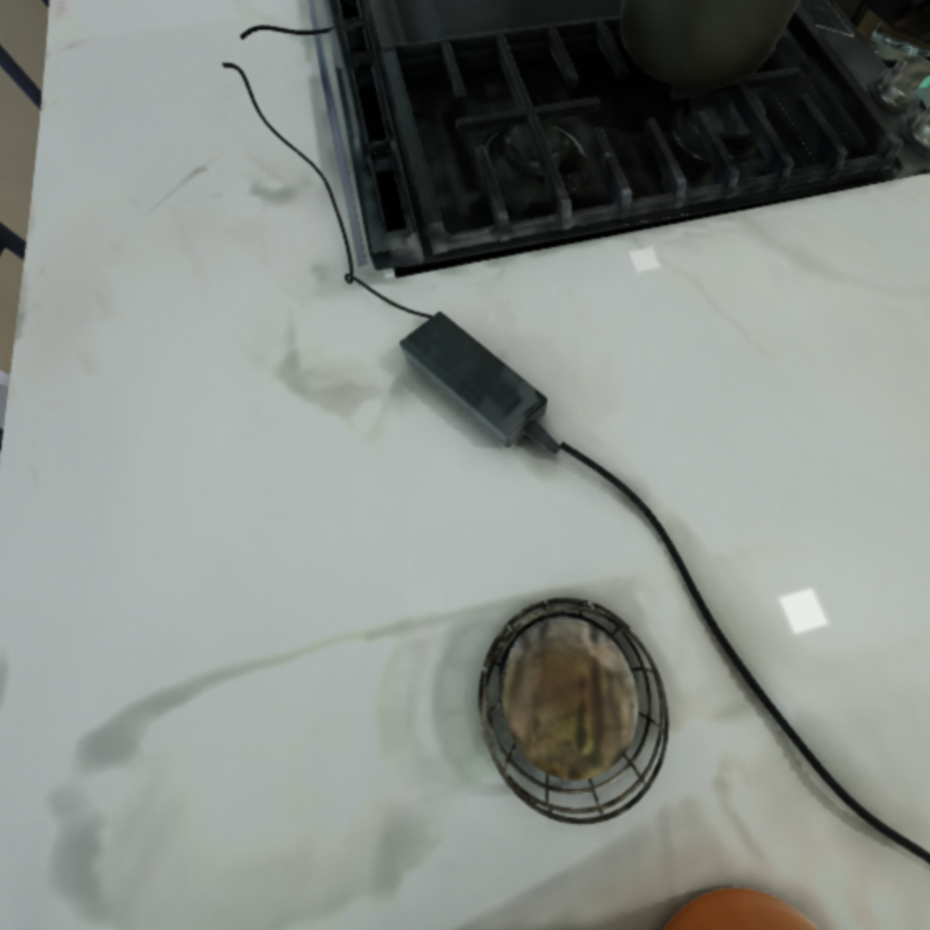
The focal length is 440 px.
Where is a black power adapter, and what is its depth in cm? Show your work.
Location: (474, 395)
Endpoints: (416, 329), (559, 450)
Span in the image = sqrt((559 - 416)^2 + (450 - 329)^2) = 187 px
Physical span: about 15.2 cm
Depth = focal length * physical span / span in the image = 440 * 15.2 / 187 = 35.8 cm
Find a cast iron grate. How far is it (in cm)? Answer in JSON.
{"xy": [829, 70], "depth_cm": 49.3}
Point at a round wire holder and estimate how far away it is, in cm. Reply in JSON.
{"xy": [484, 695], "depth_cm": 24.7}
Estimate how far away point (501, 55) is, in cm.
48.2
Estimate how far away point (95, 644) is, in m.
0.310
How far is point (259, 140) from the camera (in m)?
0.471
